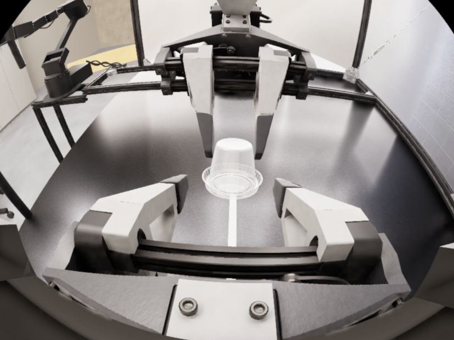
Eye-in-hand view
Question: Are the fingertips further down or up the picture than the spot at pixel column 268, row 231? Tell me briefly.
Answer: The fingertips are further up in the picture.

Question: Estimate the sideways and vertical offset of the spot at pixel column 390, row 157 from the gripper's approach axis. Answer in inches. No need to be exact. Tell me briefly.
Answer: Move 13 in right and 3 in down.

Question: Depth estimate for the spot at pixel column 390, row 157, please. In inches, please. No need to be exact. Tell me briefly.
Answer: I'd say 14 in.

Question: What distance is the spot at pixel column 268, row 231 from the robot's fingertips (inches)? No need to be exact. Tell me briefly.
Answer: My estimate: 5 in.

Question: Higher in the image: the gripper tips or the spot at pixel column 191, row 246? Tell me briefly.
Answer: The gripper tips are higher in the image.

